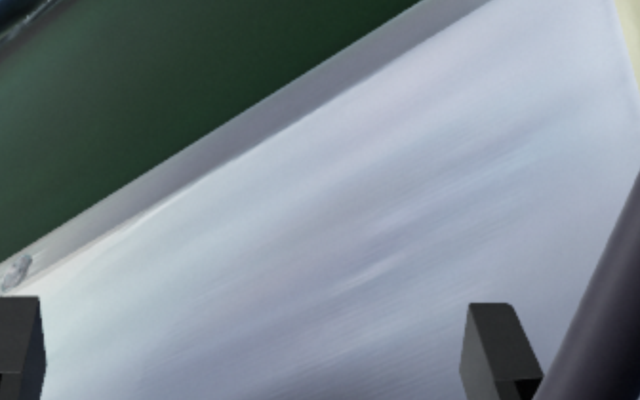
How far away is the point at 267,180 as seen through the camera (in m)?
0.454

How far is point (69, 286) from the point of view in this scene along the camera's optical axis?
517mm

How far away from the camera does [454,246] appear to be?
1.163 ft

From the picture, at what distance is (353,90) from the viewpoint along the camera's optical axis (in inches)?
17.62

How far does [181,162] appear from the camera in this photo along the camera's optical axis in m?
0.514

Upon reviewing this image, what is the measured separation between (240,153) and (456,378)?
189mm

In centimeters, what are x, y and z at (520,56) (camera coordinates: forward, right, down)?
(39.1, 7.0, -5.0)

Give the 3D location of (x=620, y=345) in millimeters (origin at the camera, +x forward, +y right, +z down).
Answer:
(118, 31, 15)

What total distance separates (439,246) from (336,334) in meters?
0.045

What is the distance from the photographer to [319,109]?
0.457 m

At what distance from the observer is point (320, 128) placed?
449 millimetres

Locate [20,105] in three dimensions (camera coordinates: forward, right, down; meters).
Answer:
(0.741, -0.206, -0.065)

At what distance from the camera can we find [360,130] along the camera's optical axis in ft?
1.411

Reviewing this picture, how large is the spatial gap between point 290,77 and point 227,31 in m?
0.091

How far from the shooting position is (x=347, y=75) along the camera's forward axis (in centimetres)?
46.0

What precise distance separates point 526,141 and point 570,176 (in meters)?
0.027
